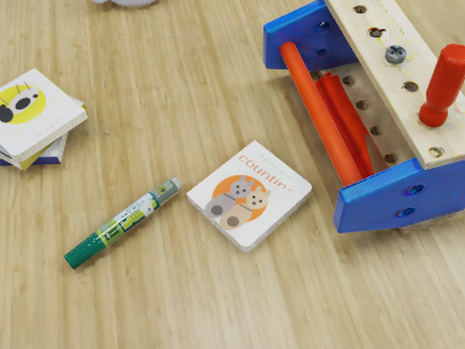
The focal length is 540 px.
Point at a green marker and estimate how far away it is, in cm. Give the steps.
Position in the image: (136, 213)
Edges: (100, 239), (179, 180)
Span in the image = sqrt((179 - 100)^2 + (239 - 180)^2) = 99 px
True span: about 9.7 cm
Distance = focal length * true span / span in the image = 540 * 9.7 / 99 = 52.9 cm
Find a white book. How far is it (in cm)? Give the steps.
Position in the image: (247, 180)
Edges: (214, 226), (283, 162)
Span in the image = sqrt((283 - 214)^2 + (226 - 162)^2) = 94 px
True span: about 10.1 cm
Distance = focal length * true span / span in the image = 540 * 10.1 / 94 = 58.0 cm
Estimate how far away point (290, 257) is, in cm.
52.3
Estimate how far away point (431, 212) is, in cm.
52.4
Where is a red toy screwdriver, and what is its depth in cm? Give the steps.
Position in the image: (454, 60)
Edges: (431, 79), (458, 91)
Span in the image = sqrt((458 - 431)^2 + (91 - 79)^2) = 30 px
True span: about 2.4 cm
Distance = focal length * true span / span in the image = 540 * 2.4 / 30 = 43.2 cm
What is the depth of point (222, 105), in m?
0.648
